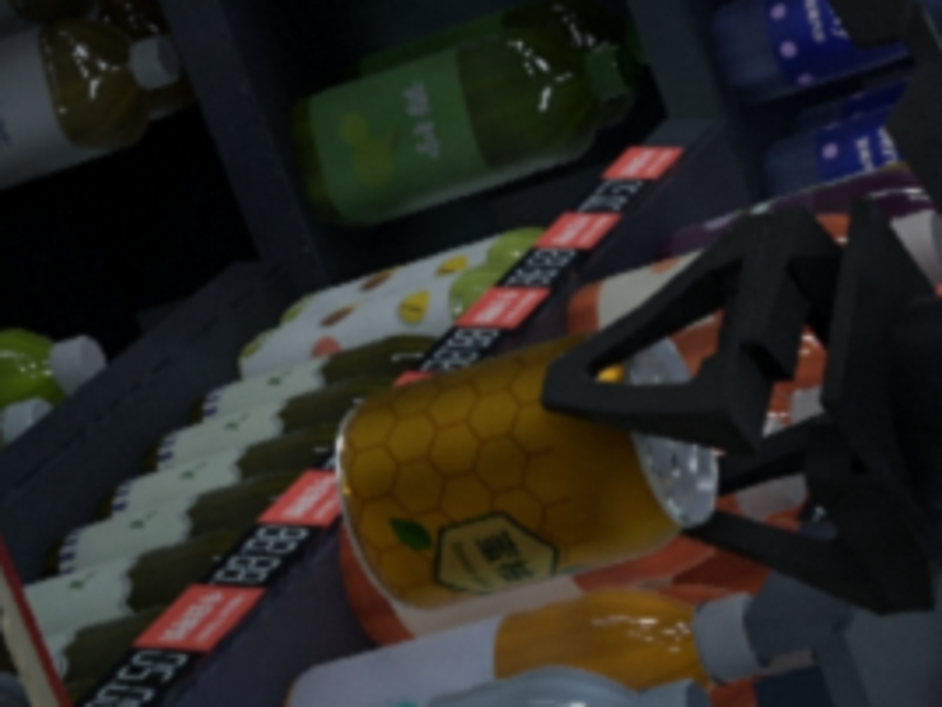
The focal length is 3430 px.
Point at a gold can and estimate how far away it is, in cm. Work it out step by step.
Location: (432, 523)
Edges: (491, 357), (555, 580)
Size in the image = √((555 - 491)² + (580 - 357)²) = 232 px
Actual size ≈ 6.5 cm
Distance from the camera = focal length · actual size / size in the image = 3430 · 6.5 / 232 = 96.1 cm
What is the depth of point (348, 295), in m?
2.09
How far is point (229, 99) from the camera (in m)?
2.21
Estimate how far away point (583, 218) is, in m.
1.84
